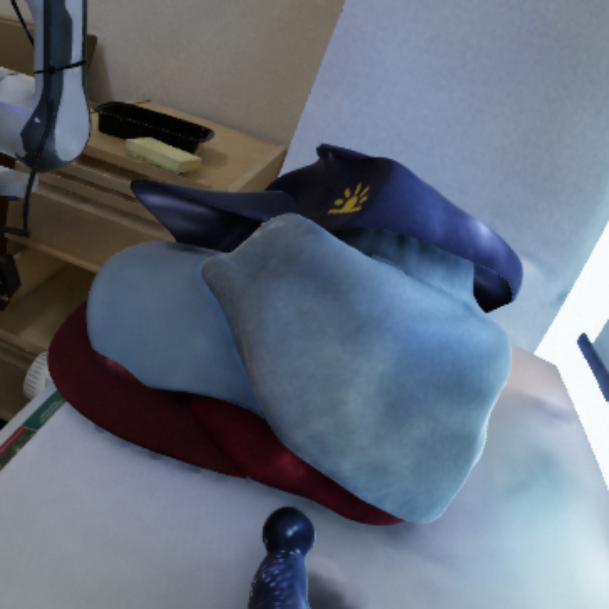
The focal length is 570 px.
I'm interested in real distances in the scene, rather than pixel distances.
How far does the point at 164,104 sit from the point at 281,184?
3.710 ft

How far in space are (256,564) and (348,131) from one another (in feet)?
1.491

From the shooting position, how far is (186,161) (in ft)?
2.891

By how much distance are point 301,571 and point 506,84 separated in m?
0.507

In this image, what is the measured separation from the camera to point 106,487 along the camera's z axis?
0.823 ft

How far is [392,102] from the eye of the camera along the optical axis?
1.839ft

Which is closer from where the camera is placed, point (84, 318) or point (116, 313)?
point (116, 313)

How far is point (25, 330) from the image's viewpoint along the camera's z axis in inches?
37.14

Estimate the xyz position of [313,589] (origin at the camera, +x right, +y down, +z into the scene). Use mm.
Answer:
(5, 132, 243)

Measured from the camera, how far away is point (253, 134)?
4.502 ft

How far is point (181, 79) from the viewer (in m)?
1.346

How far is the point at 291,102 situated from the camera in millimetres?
1328

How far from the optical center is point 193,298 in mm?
311

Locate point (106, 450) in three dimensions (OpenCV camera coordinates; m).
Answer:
(-0.100, 0.074, 0.272)

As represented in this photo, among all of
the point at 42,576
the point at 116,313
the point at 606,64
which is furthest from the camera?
the point at 606,64

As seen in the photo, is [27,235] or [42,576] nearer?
[42,576]

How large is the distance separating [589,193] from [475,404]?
38.7 centimetres

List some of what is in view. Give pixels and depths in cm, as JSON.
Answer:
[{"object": "light blue cap", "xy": [400, 412], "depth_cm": 26.6}, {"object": "dark blue cap", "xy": [363, 196], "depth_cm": 30.8}, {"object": "dark red cap", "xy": [235, 447], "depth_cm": 28.8}, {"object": "black tray", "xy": [191, 141], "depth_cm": 96.0}]
